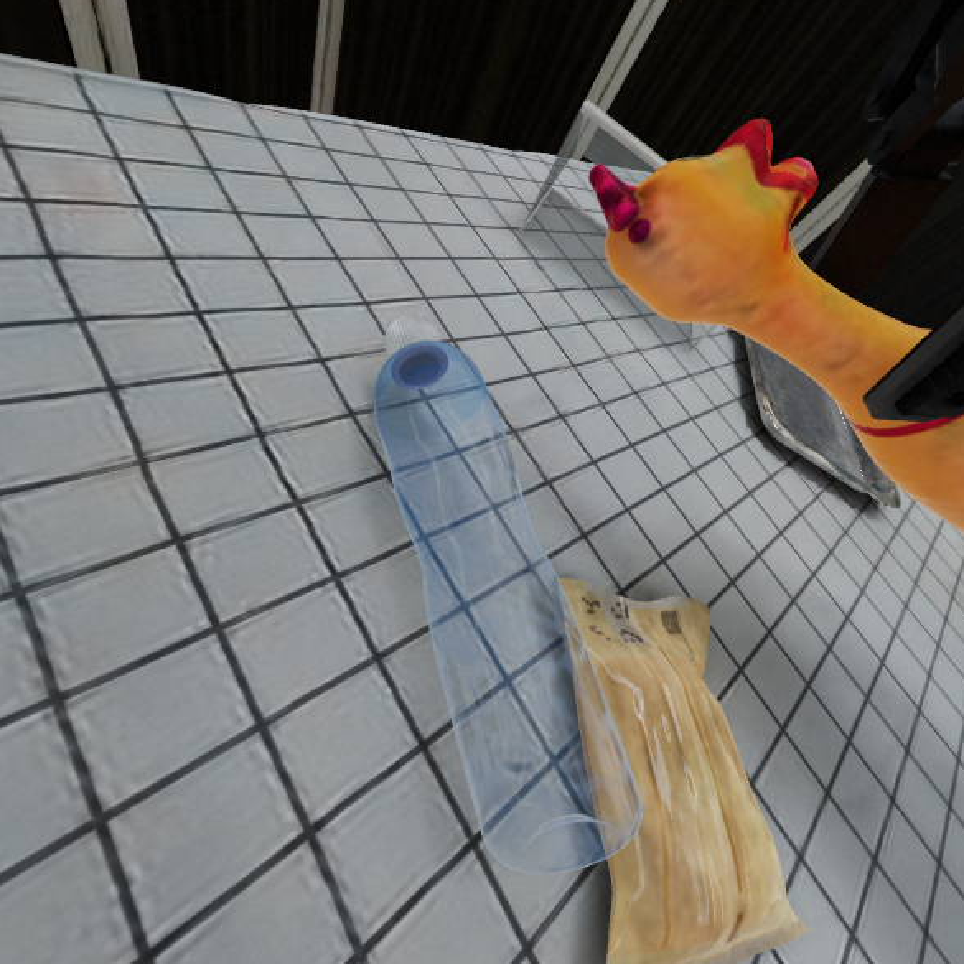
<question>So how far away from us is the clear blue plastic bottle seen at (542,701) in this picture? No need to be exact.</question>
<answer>13 cm.</answer>
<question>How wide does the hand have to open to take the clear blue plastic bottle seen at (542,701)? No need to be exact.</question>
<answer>5 cm.</answer>
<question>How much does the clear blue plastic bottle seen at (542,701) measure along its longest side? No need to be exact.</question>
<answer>19 cm.</answer>
